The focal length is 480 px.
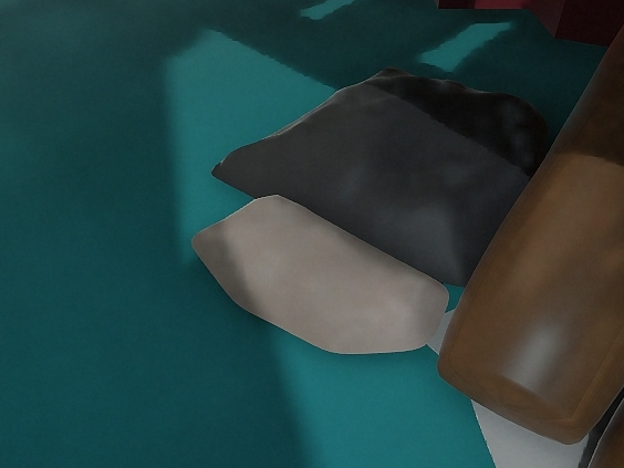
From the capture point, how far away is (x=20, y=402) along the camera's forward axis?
160 millimetres

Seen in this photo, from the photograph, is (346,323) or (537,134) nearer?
(346,323)

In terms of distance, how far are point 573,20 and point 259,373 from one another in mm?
252

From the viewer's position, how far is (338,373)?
159 mm

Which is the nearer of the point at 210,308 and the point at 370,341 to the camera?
the point at 370,341

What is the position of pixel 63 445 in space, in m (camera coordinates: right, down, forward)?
(-0.076, 0.065, 0.149)

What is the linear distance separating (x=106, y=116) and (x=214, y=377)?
0.189 meters

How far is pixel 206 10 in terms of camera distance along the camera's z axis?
38.5 cm

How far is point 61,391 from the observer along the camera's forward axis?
162 mm

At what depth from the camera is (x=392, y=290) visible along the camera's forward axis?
0.514 ft

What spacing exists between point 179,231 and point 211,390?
7.8 cm

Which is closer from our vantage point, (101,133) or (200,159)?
(200,159)

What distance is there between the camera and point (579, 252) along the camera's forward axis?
0.431 feet

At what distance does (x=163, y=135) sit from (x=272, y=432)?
17.8 centimetres

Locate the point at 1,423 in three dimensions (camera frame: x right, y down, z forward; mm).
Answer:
(-99, 61, 156)

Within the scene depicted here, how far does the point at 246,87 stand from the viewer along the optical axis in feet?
0.968

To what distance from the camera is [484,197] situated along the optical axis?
186 millimetres

